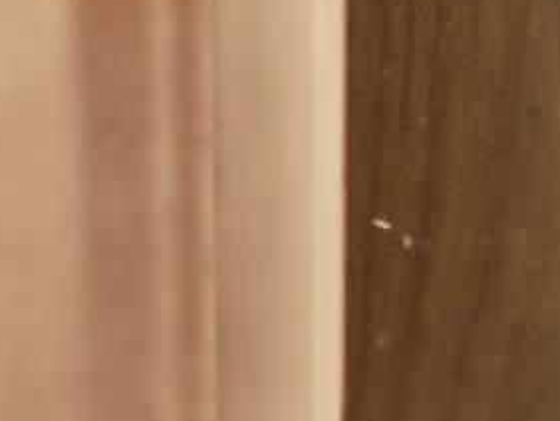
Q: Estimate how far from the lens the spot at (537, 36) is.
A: ~24.3 cm
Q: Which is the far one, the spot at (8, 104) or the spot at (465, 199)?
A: the spot at (465, 199)
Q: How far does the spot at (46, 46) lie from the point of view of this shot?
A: ~13.0 cm
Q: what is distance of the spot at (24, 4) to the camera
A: ~13.0 cm
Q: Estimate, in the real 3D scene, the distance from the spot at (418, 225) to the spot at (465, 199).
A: ~1.4 cm
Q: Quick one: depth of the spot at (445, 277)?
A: ~25.9 cm
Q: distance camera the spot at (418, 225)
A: ~25.8 cm
